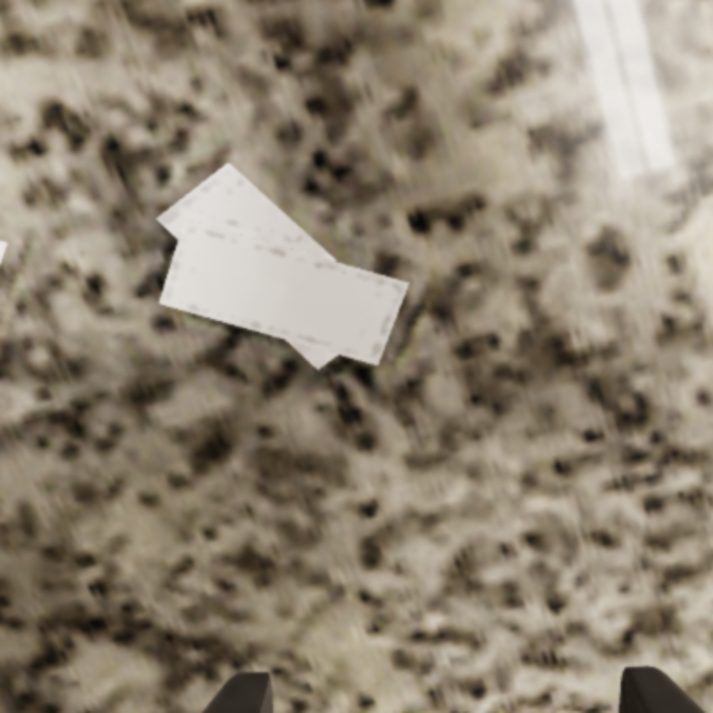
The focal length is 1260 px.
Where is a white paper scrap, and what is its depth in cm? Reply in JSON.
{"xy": [348, 325], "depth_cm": 14.3}
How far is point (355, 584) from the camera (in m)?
0.16
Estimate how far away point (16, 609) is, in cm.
15.9
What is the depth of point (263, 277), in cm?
14.1
